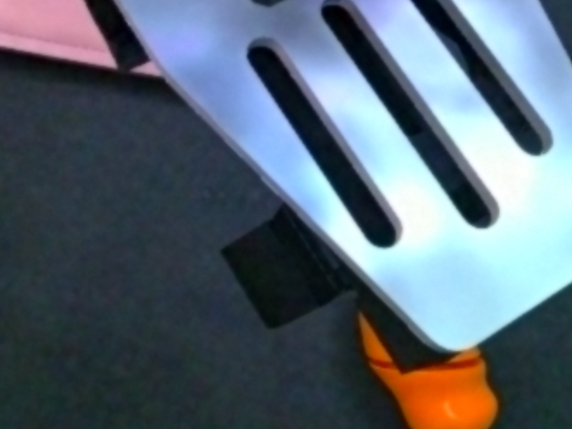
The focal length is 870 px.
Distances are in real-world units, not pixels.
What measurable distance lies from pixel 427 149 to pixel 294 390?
0.222m

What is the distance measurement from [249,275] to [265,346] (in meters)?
0.187

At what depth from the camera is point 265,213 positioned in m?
0.371

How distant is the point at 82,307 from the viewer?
1.165ft

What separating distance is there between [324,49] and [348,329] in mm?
233

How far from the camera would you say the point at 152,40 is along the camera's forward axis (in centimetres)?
13.6

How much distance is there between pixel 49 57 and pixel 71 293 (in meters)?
0.103

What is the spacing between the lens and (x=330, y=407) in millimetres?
353

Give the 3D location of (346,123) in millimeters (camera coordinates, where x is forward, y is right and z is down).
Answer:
(139, 9, -14)

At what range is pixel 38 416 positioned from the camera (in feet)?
1.124

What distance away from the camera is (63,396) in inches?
13.60

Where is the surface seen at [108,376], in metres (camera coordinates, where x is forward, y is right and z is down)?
(0.349, -0.072, 0.065)

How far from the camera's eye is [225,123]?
0.135 meters

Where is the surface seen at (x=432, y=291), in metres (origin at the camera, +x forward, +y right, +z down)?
(0.134, 0.021, 0.011)

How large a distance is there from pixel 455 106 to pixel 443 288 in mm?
30

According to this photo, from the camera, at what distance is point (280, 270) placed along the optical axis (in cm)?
17.2

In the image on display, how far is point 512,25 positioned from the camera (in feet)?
0.488
